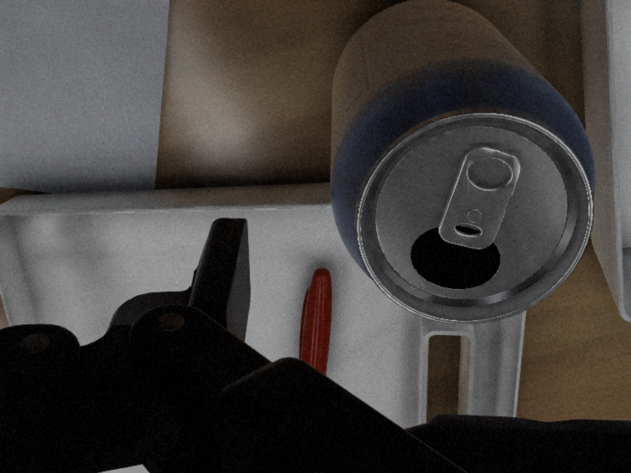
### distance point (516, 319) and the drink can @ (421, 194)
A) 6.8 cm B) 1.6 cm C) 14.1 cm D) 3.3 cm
C) 14.1 cm

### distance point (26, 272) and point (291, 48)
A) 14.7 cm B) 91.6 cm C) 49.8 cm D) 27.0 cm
A) 14.7 cm

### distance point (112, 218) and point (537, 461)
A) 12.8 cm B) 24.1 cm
B) 24.1 cm

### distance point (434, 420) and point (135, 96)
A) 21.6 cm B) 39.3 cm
A) 21.6 cm

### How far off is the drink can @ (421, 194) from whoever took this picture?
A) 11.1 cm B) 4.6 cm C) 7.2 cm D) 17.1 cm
D) 17.1 cm

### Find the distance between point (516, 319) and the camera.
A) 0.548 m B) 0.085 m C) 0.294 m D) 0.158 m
C) 0.294 m

